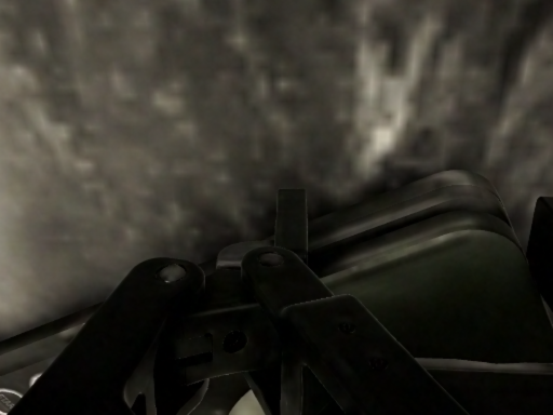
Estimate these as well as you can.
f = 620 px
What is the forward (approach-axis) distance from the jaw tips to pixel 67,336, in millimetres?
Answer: Roughly 8 millimetres.
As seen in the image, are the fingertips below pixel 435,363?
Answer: No.
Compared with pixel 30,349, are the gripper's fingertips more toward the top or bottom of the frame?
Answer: The gripper's fingertips are nearer the top of the frame than pixel 30,349.
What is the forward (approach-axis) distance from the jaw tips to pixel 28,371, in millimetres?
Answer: Roughly 10 millimetres.
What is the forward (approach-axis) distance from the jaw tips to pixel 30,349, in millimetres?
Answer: Roughly 9 millimetres.
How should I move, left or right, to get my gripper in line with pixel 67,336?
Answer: left
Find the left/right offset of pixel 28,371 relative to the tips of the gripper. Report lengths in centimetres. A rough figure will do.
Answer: Maybe 12 centimetres left.
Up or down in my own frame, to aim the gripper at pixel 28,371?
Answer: Go down.
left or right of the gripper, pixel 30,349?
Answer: Easy: left.
